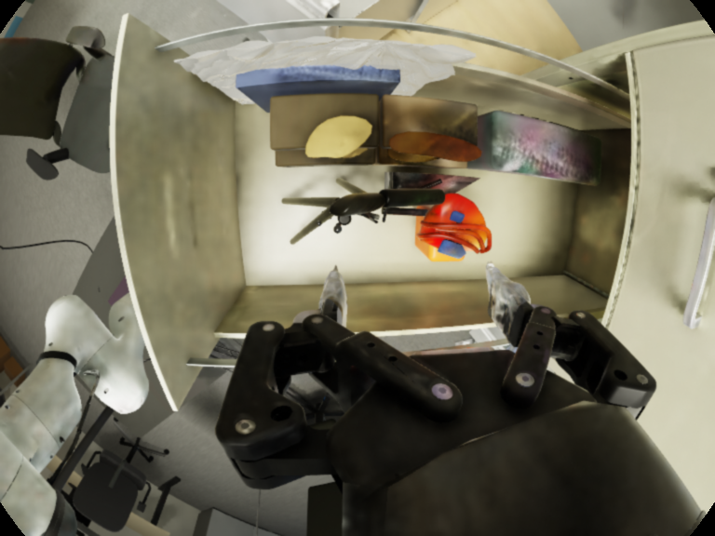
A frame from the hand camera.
### Along the line the hand is pointing, how far ahead of the fingertips does the dark patterned case located at (563, 152) lie, in cm? No need to be exact. Use a full sentence.
The fingertips would draw even with the dark patterned case located at (563, 152) after a forward move of 20 centimeters.

### If the end effector should aim straight at the small black tripod located at (414, 197), what in-plane move is needed, in cm? No need to be exact. Use a full sentence.
The planar move that aligns the end effector with the small black tripod located at (414, 197) is 2 centimeters right and 3 centimeters up.

### Where is the clear bag located at (332, 69) vertically relative to where my hand is pointing, in the wrist camera image, in cm? No need to be exact. Use a full sentence.
In the tool frame, the clear bag located at (332, 69)'s up/down displacement from the approach line is 17 centimeters up.

### What is the projected distance from the fingertips to the small black tripod located at (414, 197) along the approach direction, in cm? No need to be exact. Use a full sentence.
Depth-wise, along the approach, the small black tripod located at (414, 197) lies in front of the fingers by 10 centimeters.

